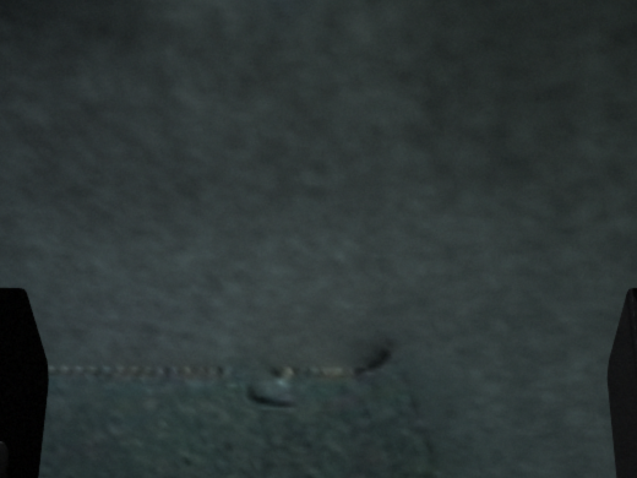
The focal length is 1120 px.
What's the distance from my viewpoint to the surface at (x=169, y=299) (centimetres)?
106.3
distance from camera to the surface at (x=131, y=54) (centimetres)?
85.8
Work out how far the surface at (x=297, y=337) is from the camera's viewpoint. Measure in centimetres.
105.9
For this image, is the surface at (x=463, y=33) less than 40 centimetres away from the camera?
no
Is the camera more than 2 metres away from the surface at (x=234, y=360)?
no
